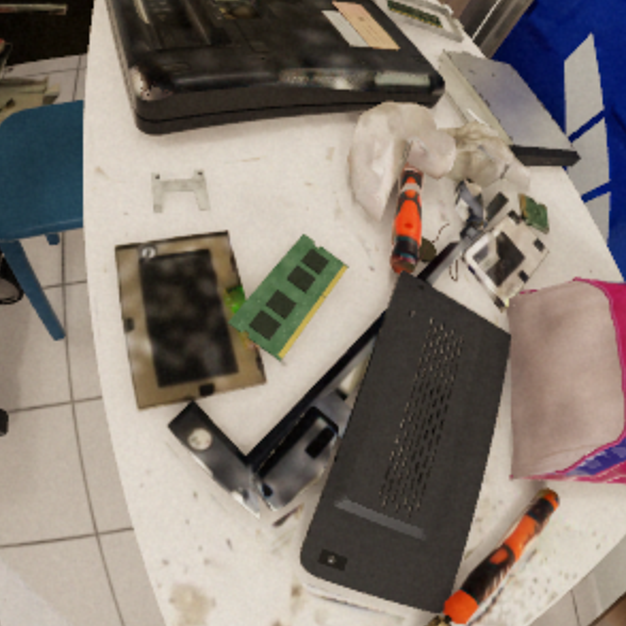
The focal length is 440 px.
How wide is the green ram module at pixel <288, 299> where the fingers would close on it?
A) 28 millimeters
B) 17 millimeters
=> A) 28 millimeters
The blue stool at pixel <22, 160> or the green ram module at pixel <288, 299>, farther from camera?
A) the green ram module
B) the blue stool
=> B) the blue stool
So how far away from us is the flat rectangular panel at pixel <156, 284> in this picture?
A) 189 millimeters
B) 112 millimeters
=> A) 189 millimeters
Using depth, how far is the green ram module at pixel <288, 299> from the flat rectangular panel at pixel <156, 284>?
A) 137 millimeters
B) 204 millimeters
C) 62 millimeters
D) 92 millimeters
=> C) 62 millimeters
